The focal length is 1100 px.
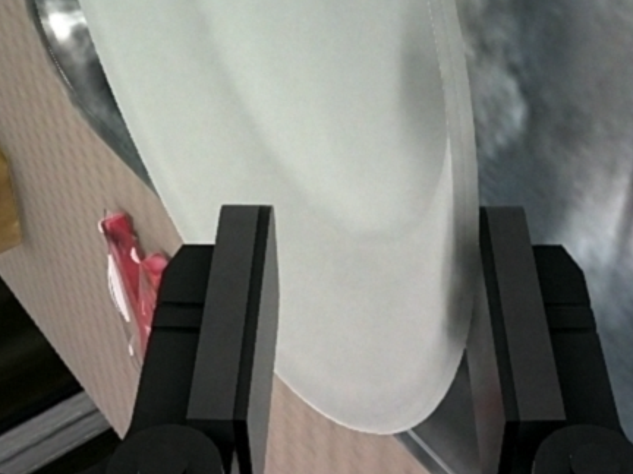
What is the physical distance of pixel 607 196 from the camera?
0.177 m

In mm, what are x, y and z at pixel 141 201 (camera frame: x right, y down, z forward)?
(-60, -12, 380)

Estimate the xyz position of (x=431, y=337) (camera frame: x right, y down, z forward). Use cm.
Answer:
(1.7, 1.5, 16.6)

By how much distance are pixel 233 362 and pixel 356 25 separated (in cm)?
8.3

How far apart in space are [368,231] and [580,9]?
0.235 ft

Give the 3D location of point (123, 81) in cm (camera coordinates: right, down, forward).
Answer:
(-4.9, -4.0, 28.3)

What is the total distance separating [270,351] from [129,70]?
15.1 centimetres

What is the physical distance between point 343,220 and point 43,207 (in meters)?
0.297

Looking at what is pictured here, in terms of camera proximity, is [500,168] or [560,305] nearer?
[560,305]

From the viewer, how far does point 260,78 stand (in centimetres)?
24.3

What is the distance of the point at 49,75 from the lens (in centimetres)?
40.3

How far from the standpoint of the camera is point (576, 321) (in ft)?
0.442

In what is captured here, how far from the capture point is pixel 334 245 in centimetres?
23.1

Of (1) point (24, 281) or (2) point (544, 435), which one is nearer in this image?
(2) point (544, 435)

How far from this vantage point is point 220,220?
14.3 centimetres

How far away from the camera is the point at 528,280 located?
0.134 meters

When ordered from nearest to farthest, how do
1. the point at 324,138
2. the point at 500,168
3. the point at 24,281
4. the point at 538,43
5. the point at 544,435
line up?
the point at 544,435 < the point at 538,43 < the point at 500,168 < the point at 324,138 < the point at 24,281

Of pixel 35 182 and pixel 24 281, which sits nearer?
pixel 35 182

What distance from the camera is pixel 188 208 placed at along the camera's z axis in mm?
274

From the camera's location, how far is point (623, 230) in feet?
0.583

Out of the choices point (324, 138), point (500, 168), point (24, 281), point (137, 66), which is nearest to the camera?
point (500, 168)
